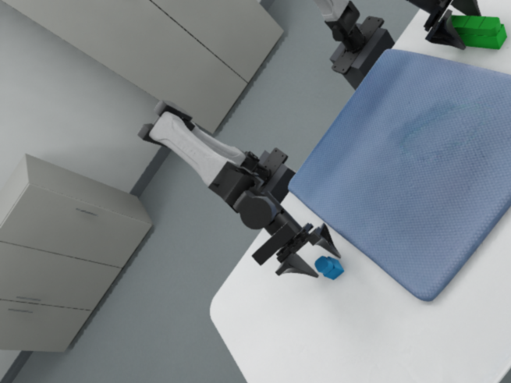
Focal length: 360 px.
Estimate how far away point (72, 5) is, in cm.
182.4
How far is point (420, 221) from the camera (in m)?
0.685
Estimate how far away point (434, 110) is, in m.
0.757
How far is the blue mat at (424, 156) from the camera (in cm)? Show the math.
True span ≈ 44.7 cm
Edge pixels: (355, 246), (493, 70)
Span in the image = √((493 − 355)² + (246 − 70)²) = 224 px
Depth = focal length × true span ÷ span in the image = 360 × 44.7 ÷ 224 = 71.8 cm
